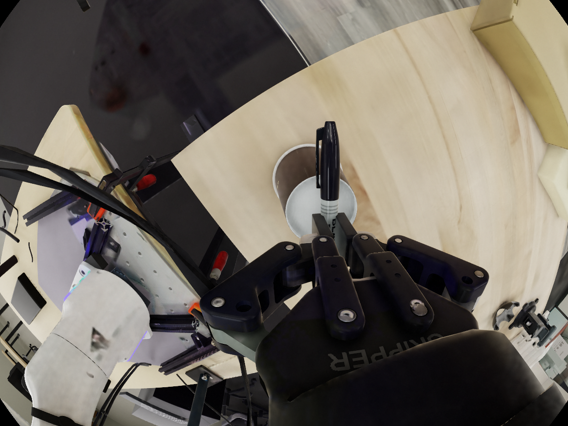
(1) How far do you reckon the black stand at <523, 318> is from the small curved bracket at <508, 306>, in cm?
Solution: Best guess: 23.5 centimeters.
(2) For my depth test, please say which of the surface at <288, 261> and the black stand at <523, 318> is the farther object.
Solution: That's the black stand at <523, 318>.
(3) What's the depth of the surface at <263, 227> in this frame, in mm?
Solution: Maybe 315 millimeters.
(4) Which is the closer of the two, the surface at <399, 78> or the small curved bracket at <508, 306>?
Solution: The surface at <399, 78>, I think.
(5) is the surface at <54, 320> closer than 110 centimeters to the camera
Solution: yes
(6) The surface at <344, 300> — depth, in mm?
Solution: It's 72 millimeters away.
